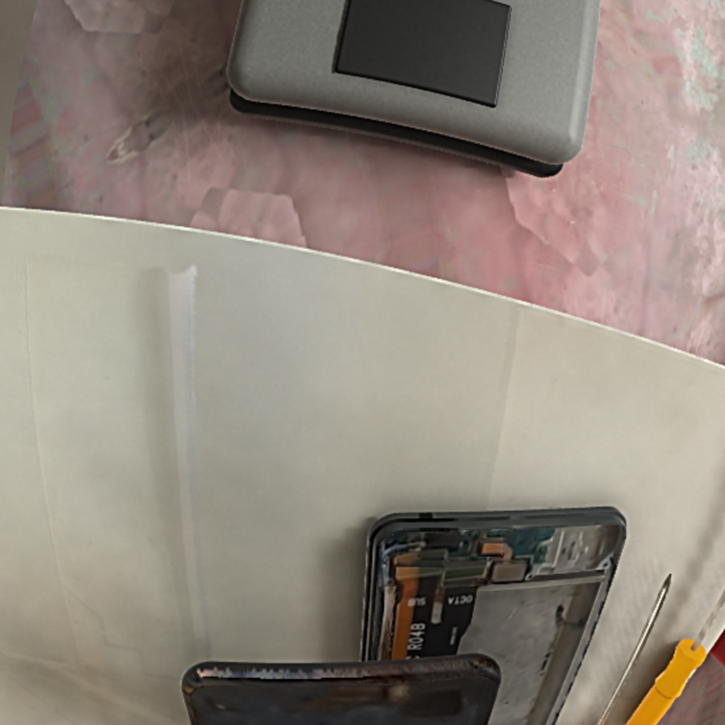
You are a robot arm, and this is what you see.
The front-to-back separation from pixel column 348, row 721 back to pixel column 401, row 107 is 49.1 cm.
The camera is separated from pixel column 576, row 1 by 55.0 cm.
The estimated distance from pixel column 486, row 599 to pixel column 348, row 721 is 5.4 cm.
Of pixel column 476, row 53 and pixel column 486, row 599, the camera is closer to pixel column 486, row 599.
